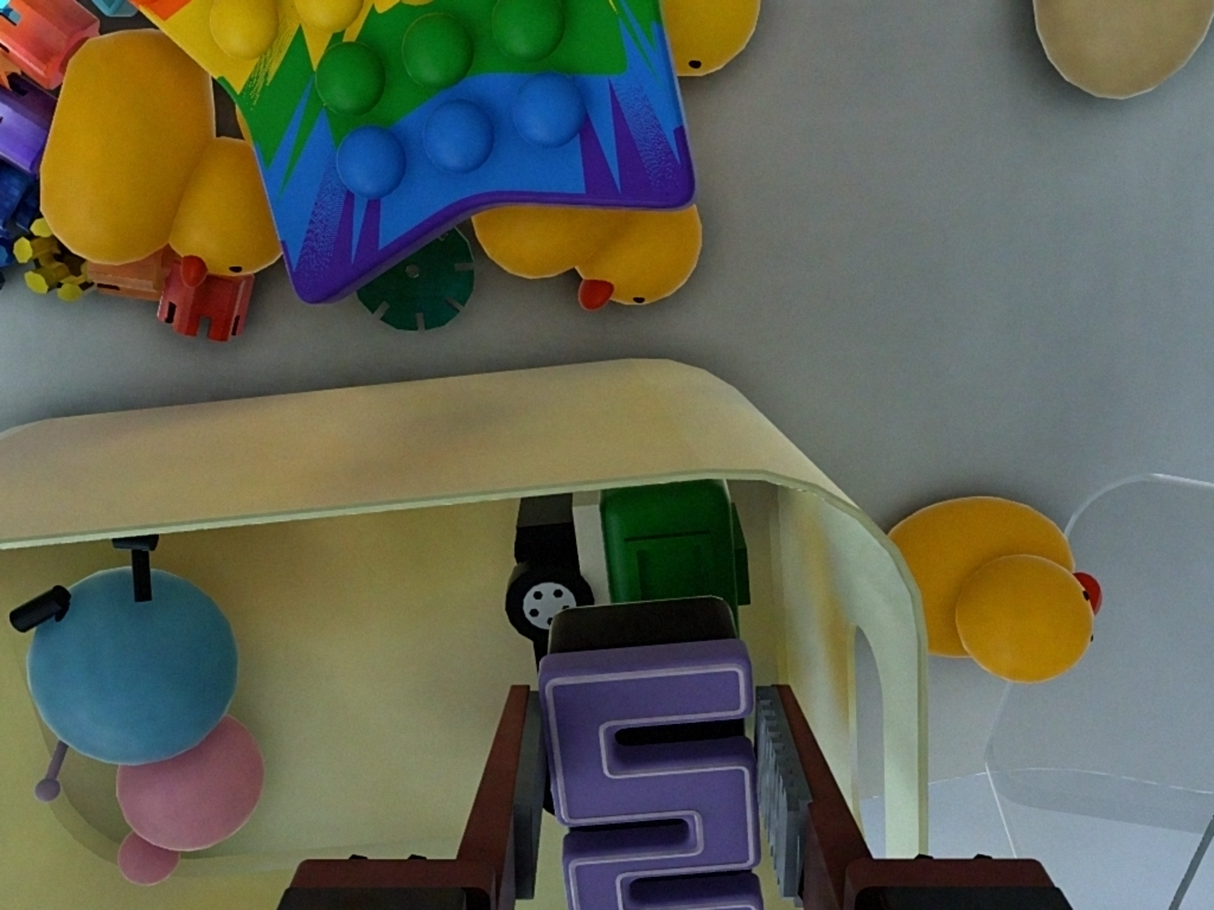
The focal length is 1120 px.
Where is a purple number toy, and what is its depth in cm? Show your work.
Location: (625, 704)
Edges: (549, 762), (753, 751)
Apparent size = sqrt((753 - 549)^2 + (762 - 751)^2) = 204 px
Actual size: about 3.9 cm
Depth = focal length * actual size / apparent size = 1120 * 3.9 / 204 = 21.4 cm
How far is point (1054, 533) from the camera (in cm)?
27.7
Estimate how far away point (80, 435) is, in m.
0.253
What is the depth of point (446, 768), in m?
0.322
